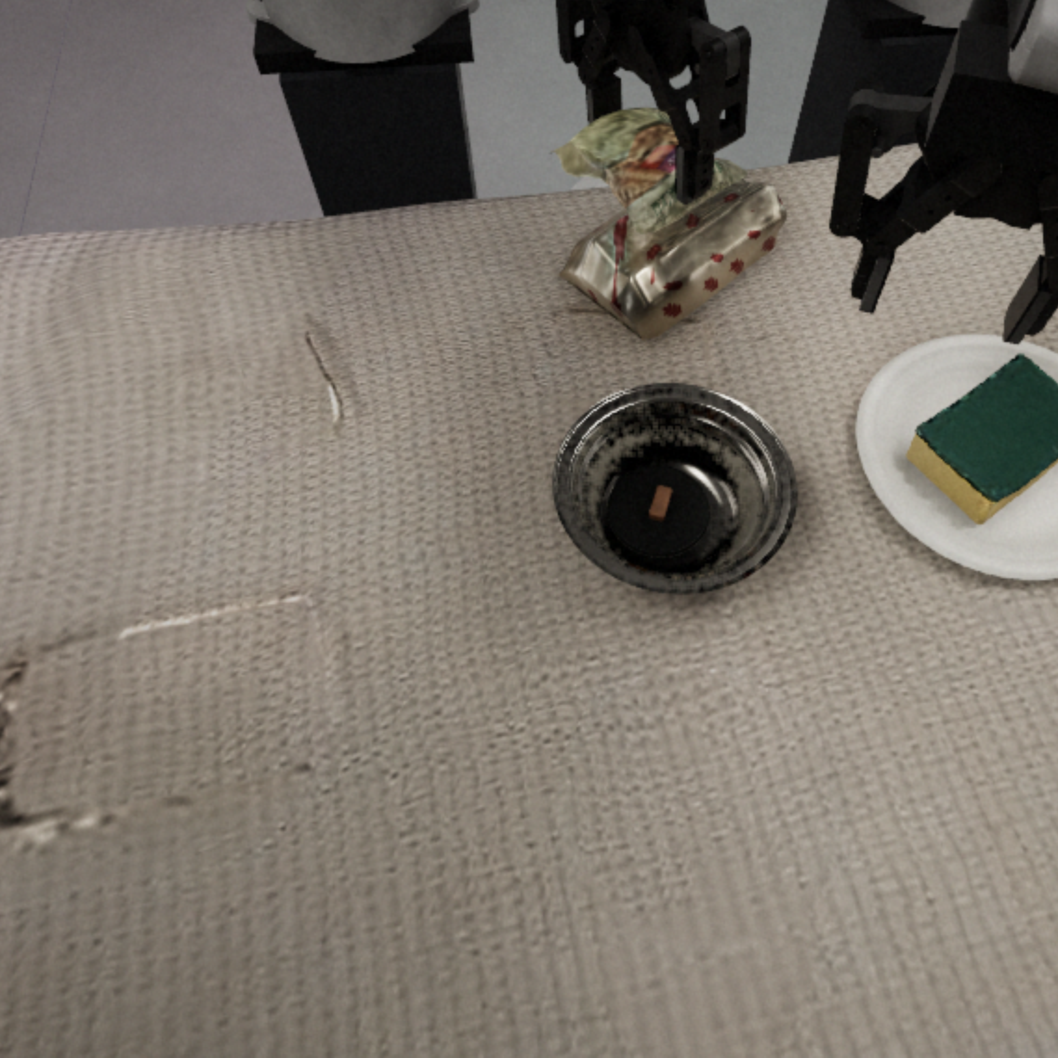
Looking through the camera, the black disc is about 493 millimeters away.
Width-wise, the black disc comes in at 59 millimeters.
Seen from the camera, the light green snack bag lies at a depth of 528 millimeters.
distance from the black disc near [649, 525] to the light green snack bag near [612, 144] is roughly 235 millimeters
